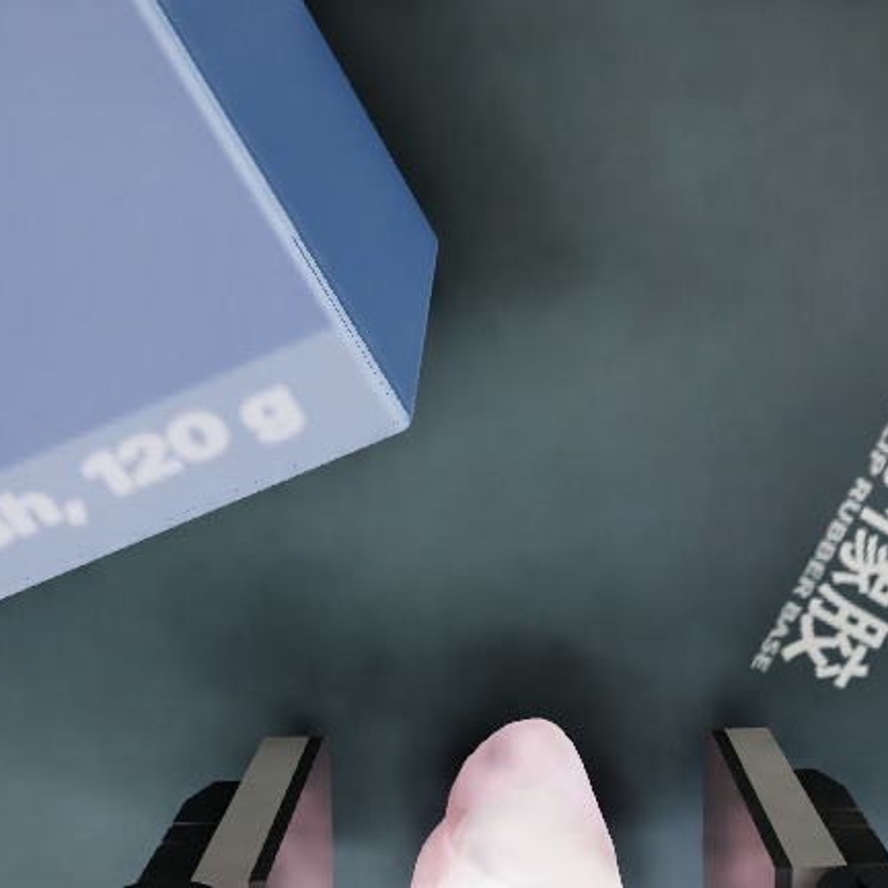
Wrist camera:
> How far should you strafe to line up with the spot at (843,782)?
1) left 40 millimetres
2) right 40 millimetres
2)
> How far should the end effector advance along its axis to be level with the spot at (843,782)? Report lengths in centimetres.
1.0 centimetres
